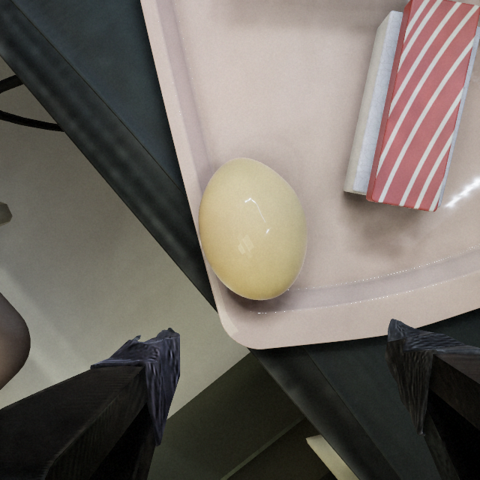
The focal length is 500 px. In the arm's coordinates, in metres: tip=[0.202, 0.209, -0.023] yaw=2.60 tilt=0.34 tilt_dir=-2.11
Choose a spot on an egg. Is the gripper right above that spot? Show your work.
Egg: pixel (241, 208)
Where the gripper would land: (273, 298)
Offset right in the picture ≈ -0.012 m
Offset up in the picture ≈ 0.037 m
Picture right, in the arm's axes = (cos(yaw), sin(yaw)) = (cos(2.60), sin(2.60)) = (-0.857, 0.516)
Picture up, in the arm's axes = (-sin(yaw), cos(yaw)) = (-0.516, -0.857)
Move = offset right * picture right + offset up * picture up = -0.012 * (-0.857, 0.516) + 0.037 * (-0.516, -0.857) = (-0.009, -0.038) m
New position = tip + move = (0.202, 0.209) + (-0.009, -0.038) = (0.193, 0.171) m
Distance to move = sqrt((-0.009)^2 + (-0.038)^2) = 0.039 m
Lined up (within 0.02 m)? 0.039 >= 0.02, so no
